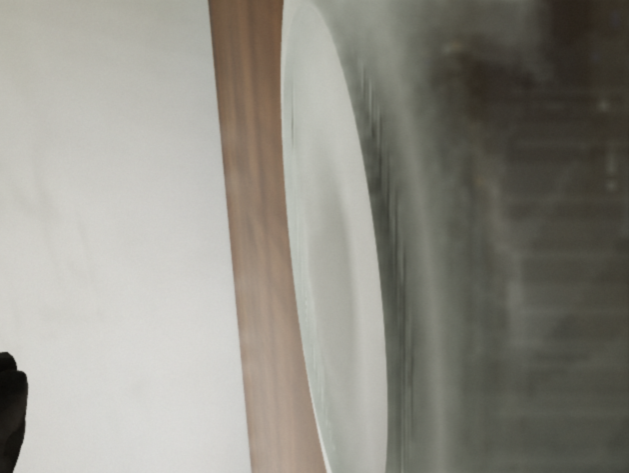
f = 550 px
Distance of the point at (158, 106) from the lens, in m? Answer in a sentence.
From where the picture was taken, the point at (158, 106) is about 0.389 metres away.
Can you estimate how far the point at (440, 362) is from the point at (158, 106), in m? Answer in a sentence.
The straight-line distance between the point at (158, 106) and the point at (440, 362) is 0.367 metres.
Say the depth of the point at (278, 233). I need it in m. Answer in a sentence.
The photo places the point at (278, 233) at a depth of 0.323 metres.
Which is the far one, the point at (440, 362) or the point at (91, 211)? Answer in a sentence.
Measured from the camera, the farther of the point at (440, 362) and the point at (91, 211) is the point at (91, 211).
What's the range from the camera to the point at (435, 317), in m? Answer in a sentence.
The estimated depth of the point at (435, 317) from the camera is 0.062 metres.
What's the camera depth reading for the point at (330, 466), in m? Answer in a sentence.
Seen from the camera, the point at (330, 466) lies at a depth of 0.152 metres.
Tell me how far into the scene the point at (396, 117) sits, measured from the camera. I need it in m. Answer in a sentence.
The point at (396, 117) sits 0.068 metres from the camera.
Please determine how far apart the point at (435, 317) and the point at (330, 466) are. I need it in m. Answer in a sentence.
The point at (330, 466) lies at a distance from the point at (435, 317) of about 0.106 metres.
